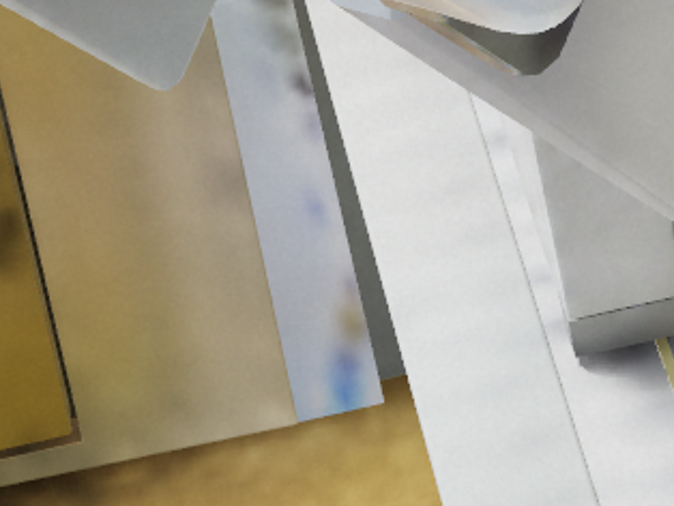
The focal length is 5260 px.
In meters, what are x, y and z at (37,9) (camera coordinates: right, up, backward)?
(-0.033, 0.027, -0.582)

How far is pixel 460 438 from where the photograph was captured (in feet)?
2.11

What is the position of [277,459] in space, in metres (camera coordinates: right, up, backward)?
(-0.014, -0.048, -1.210)

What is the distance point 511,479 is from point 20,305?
1.911 ft

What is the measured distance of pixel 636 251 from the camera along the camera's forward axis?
65.3 cm

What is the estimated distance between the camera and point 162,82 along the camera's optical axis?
0.60m

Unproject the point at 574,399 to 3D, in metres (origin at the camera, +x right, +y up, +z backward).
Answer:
(0.029, -0.018, -0.649)

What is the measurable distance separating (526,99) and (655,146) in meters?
0.02

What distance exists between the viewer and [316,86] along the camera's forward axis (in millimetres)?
1224

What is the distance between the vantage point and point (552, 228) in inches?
25.64

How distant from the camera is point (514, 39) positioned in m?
0.49

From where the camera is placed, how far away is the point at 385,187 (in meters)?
0.72

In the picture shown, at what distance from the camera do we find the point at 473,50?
1.620ft

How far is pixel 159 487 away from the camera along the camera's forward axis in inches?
47.64
